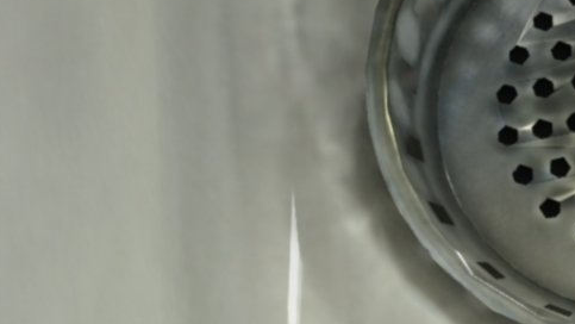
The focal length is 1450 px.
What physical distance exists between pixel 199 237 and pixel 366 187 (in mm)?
33

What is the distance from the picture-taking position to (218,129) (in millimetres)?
235

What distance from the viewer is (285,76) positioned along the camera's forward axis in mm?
249

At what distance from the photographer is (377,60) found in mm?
217

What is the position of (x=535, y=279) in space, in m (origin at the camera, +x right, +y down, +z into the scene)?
(0.038, 0.018, 0.221)

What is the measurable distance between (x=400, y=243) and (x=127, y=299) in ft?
0.201

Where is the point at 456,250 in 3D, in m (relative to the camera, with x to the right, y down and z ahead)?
(0.024, 0.013, 0.207)

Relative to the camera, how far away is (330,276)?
8.96 inches

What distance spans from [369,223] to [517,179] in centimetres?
2.5

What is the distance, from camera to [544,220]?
0.732 feet

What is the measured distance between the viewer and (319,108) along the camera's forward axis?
24.7 cm

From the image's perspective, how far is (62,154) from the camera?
16.9cm

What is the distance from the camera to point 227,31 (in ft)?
0.820

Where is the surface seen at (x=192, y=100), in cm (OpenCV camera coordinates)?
(-1.5, -1.0, 23.4)

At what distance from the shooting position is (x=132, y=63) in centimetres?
21.1
